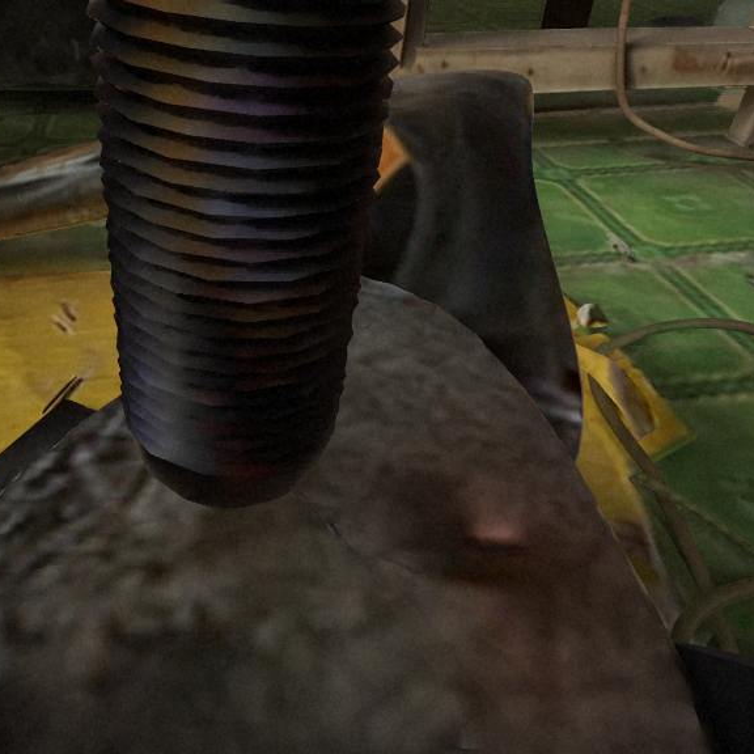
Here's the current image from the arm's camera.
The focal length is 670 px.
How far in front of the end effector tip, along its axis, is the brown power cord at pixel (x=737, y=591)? 15.8 centimetres.
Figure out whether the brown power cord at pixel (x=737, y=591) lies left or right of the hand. Right.
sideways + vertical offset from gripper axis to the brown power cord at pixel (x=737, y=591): Right 16.3 centimetres; down 6.4 centimetres.
